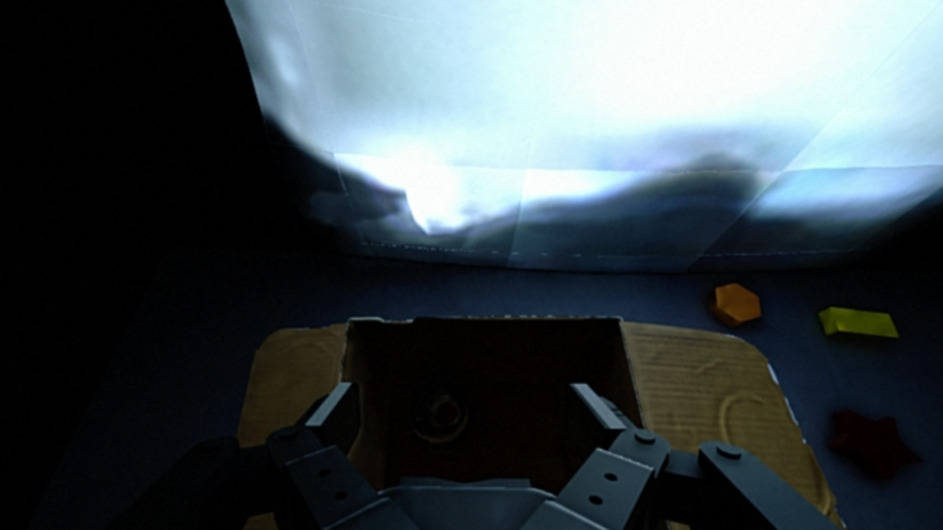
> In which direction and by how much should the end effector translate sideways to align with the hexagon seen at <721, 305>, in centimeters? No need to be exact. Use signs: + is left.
-30
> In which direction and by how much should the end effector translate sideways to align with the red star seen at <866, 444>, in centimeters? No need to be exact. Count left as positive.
-38
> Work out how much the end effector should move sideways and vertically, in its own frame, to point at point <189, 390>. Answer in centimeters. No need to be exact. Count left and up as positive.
(30, -10)
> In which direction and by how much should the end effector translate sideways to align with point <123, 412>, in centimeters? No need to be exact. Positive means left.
36
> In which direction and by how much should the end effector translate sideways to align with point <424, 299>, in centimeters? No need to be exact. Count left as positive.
4
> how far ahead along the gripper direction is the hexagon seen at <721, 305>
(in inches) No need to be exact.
10
